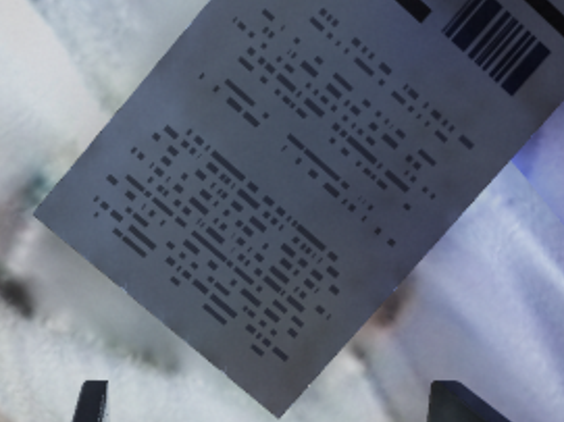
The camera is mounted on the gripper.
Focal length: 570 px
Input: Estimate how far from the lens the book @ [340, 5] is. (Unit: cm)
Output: Looks like 23.2 centimetres.
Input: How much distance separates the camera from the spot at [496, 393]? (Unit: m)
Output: Somewhere near 0.251 metres.
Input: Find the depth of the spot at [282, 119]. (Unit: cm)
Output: It's about 22.7 centimetres away.
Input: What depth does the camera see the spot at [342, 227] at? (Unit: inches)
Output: Approximately 9.2 inches.
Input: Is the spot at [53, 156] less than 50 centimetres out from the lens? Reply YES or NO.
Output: YES
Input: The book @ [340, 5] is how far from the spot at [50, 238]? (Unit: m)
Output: Best guess: 0.142 metres.
